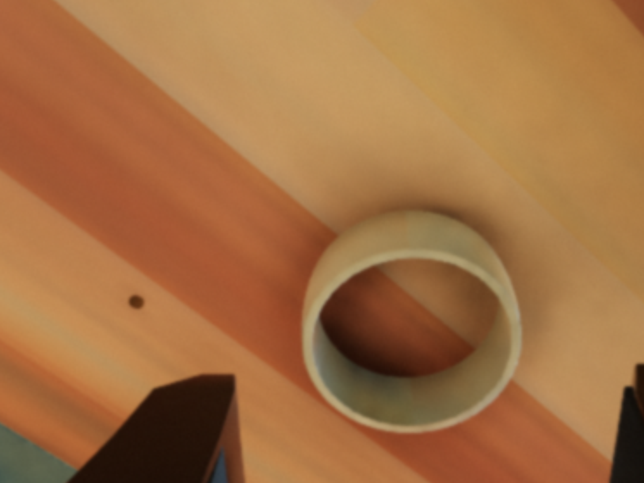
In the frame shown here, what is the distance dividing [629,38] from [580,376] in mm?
66

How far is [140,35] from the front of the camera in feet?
0.449

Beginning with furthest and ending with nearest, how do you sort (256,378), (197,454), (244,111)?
(256,378) → (244,111) → (197,454)

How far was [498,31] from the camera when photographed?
133 millimetres

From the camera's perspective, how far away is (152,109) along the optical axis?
0.142 metres

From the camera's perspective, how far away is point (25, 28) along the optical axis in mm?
137

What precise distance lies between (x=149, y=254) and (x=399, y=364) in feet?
0.171

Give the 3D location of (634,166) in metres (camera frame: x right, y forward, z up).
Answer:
(0.054, 0.142, 0.013)

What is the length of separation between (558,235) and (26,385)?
0.354ft

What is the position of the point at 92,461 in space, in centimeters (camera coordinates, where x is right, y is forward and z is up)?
(-2.6, 9.6, -2.5)

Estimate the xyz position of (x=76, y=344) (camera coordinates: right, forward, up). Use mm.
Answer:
(-47, 163, -20)

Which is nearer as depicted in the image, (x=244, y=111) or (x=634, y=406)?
(x=634, y=406)

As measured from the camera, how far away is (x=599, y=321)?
0.510 ft

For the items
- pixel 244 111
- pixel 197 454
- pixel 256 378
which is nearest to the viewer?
pixel 197 454

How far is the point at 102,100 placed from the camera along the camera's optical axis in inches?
5.58

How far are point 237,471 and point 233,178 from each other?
0.180ft

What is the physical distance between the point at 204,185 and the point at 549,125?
60mm

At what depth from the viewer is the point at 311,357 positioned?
0.468ft

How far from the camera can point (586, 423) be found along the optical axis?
16.6cm

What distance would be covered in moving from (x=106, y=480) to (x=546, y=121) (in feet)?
0.298

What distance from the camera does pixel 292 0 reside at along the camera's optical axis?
5.24 inches

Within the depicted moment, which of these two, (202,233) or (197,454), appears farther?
(202,233)

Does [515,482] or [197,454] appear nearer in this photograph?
[197,454]
